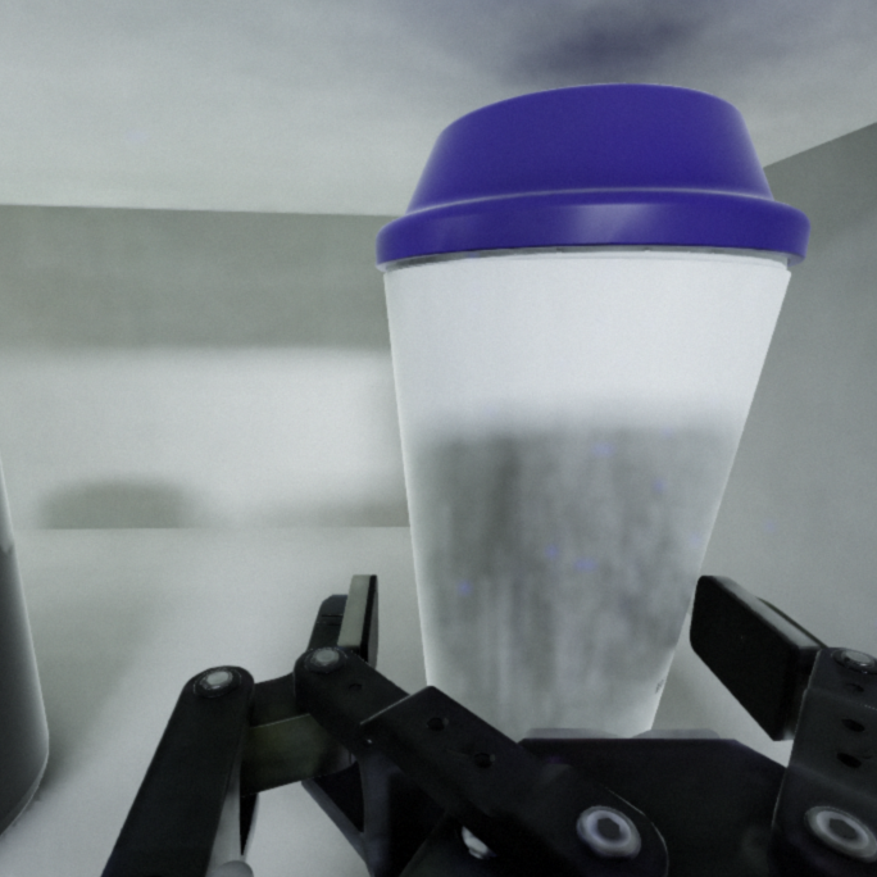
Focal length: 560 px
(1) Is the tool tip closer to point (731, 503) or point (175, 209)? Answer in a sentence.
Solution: Go with point (731, 503).
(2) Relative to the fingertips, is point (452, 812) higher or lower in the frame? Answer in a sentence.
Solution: Point (452, 812) is lower in the frame.
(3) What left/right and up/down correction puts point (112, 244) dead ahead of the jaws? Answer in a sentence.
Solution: Move 192 mm to the left and 119 mm up.
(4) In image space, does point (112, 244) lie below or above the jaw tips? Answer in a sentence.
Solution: In the picture, point (112, 244) is above the jaw tips.
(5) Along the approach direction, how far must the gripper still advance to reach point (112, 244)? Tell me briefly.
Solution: Roughly 168 mm ahead of the tips.
